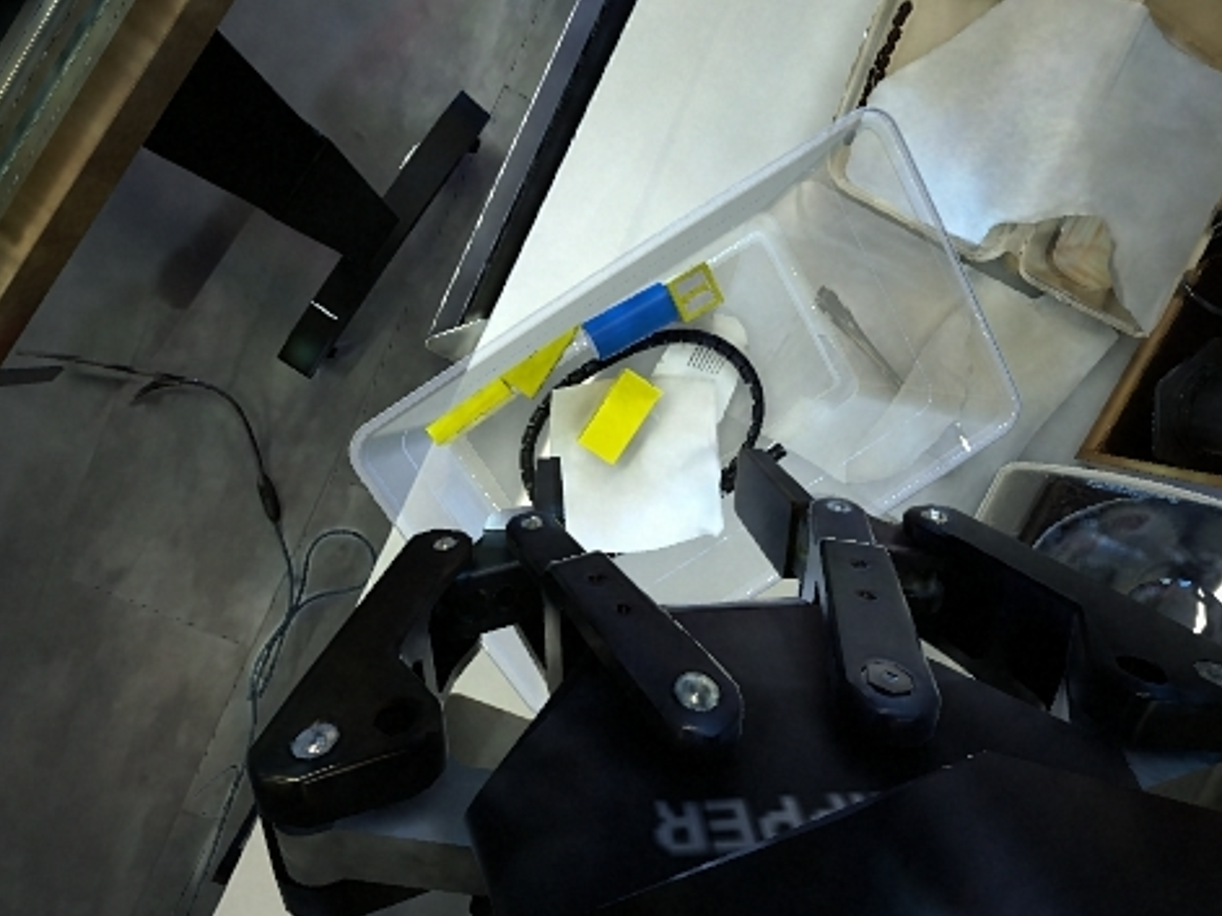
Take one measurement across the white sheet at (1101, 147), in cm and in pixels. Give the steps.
True size ~ 23.4 cm
Edges: (924, 54), (1213, 207)
Apparent size = sqrt((1213 - 924)**2 + (207 - 54)**2) = 327 px
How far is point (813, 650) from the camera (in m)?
0.087
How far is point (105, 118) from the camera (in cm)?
33.4
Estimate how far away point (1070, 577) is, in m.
0.098
